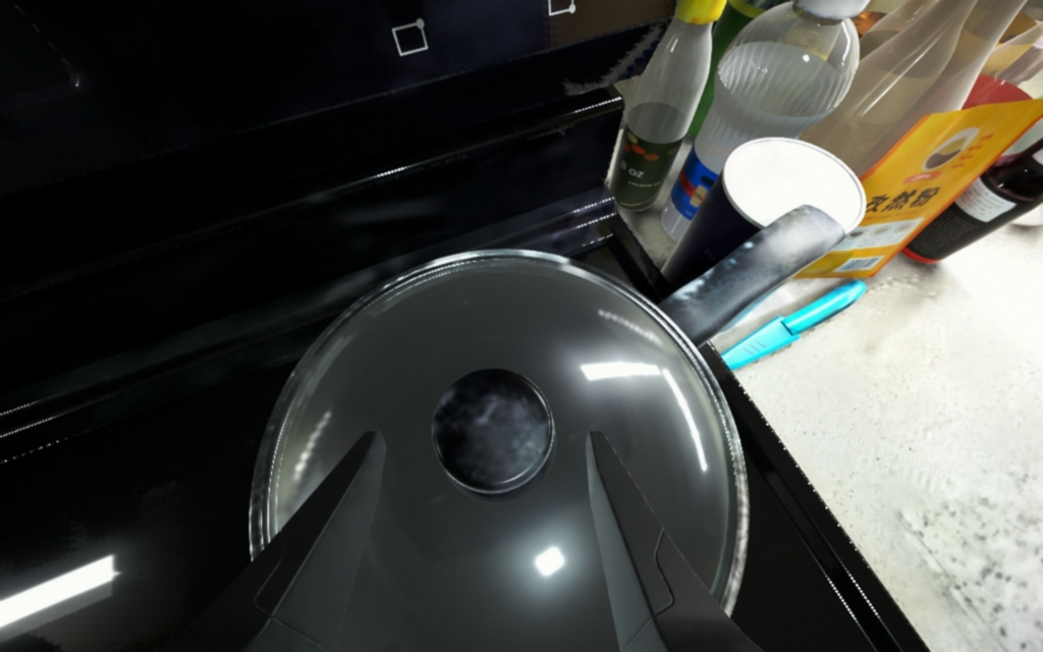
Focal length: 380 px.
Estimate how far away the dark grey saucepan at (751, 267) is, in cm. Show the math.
True span ≈ 2.6 cm
Opposite edges: (737, 248), (768, 291)
Span in pixels = √((768 − 737)² + (291 − 248)²) = 53 px
Distance = focal length × true span / span in pixels = 380 × 2.6 / 53 = 18.6 cm
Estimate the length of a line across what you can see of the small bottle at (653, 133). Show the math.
True span ≈ 15.8 cm
Opposite edges: (629, 209), (690, 24)
Span in pixels = √((690 − 629)² + (209 − 24)²) = 195 px
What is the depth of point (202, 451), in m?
0.255
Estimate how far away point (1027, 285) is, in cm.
36.5
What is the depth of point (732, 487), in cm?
15.1
